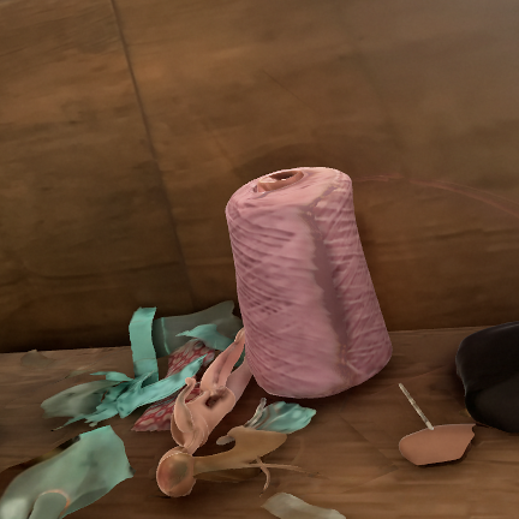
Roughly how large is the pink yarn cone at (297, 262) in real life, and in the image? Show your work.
True span ≈ 19.3 cm
Opposite edges: (275, 171), (329, 395)
Span in the image = sqrt((329 - 275)^2 + (395 - 171)^2) = 230 px
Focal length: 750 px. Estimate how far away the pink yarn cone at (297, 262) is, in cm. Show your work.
Distance = focal length * true span / span in the image = 750 * 19.3 / 230 = 62.9 cm
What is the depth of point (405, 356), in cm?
67.6
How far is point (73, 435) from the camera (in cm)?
67.4
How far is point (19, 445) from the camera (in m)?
0.68
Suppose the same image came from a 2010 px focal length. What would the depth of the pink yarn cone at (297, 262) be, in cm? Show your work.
Distance = focal length * true span / span in the image = 2010 * 19.3 / 230 = 168.7 cm
